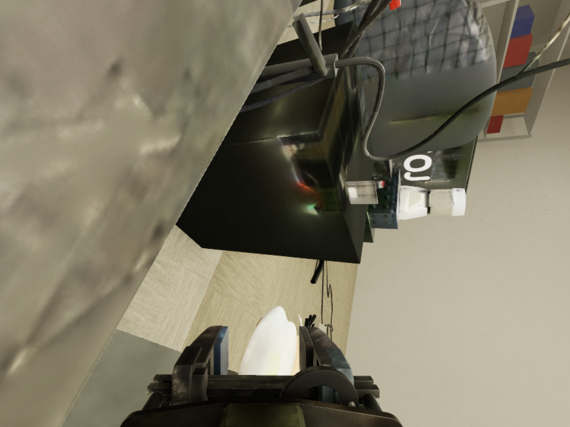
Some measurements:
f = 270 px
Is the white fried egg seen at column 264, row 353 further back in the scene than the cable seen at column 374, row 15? no
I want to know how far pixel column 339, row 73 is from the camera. 489 mm
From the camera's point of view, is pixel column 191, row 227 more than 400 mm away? yes
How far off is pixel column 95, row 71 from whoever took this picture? 108 mm
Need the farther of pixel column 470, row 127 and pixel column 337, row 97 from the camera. pixel column 470, row 127
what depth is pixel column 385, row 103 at 1060 mm
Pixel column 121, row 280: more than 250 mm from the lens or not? no
